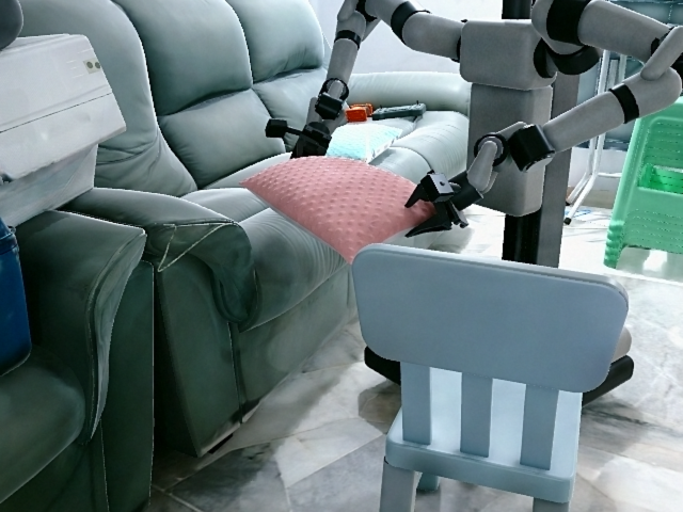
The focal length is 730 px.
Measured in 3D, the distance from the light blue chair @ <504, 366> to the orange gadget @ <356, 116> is 7.0 feet.
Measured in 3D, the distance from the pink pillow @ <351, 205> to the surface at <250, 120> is 4.3 feet.
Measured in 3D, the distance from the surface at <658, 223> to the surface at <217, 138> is 5.0 feet.
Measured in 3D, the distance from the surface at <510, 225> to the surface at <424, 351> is 2.6 feet.
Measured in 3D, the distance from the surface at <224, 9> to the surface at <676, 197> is 5.5 feet.
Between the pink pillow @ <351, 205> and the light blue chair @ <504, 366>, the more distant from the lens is the pink pillow.
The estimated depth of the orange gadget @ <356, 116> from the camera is 9.9 feet.
